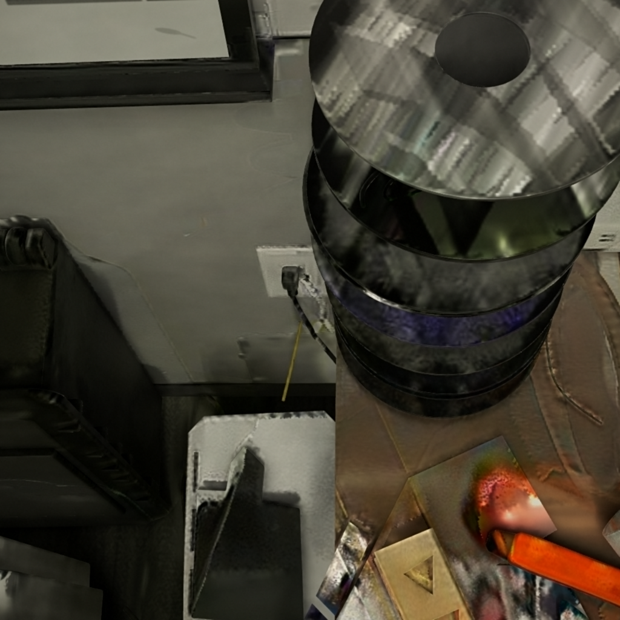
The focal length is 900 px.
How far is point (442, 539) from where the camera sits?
0.794m

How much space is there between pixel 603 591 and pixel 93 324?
2.578 feet

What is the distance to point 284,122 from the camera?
917mm

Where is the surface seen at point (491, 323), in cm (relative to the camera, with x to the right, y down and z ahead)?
(13.3, 1.0, 65.8)

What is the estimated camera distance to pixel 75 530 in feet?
5.246

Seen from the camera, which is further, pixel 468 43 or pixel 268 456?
pixel 268 456

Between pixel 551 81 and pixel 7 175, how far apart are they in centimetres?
70.7

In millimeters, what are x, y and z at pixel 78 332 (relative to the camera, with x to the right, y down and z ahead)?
(-308, 30, 1190)

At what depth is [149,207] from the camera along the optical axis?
3.527ft

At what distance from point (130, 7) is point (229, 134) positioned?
22.3cm

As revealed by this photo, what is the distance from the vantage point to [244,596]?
1130 mm

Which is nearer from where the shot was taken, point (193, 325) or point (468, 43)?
point (468, 43)

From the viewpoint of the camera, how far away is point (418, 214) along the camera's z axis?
1.783ft

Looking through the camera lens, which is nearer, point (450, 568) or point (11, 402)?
point (450, 568)

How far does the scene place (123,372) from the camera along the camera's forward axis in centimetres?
141.0

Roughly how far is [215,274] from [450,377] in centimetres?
52.7

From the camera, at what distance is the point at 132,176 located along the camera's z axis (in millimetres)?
1014
